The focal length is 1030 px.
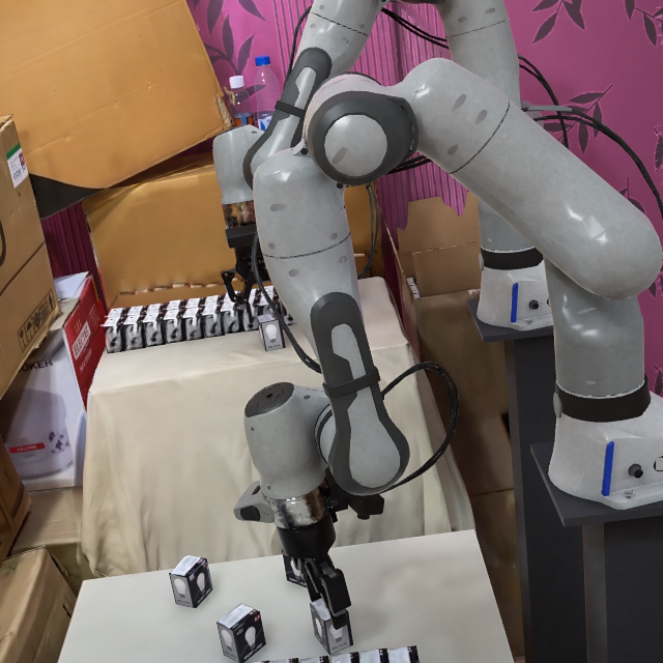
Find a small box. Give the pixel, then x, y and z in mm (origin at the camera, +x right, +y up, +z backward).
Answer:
[268, 321], at (-115, 18, -1904)

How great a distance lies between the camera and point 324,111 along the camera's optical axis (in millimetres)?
1111

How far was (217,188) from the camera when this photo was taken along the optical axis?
2131mm

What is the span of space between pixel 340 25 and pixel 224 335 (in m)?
0.64

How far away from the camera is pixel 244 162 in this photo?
1756 mm

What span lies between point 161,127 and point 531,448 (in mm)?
1059

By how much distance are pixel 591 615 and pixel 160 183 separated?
1189 millimetres

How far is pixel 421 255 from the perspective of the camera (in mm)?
2080

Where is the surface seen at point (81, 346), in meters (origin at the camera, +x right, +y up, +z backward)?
(-0.494, -0.030, -2.042)

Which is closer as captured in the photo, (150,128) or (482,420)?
(150,128)

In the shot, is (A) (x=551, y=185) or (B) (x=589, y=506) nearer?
(A) (x=551, y=185)

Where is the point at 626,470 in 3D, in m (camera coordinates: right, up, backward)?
(0.373, -0.176, -1.309)

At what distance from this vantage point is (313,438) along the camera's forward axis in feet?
4.35

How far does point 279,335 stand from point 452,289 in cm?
41.5

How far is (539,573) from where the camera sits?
210.1 cm

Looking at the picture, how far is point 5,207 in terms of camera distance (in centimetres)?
177.0

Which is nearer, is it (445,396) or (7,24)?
(7,24)

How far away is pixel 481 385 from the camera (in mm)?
2207
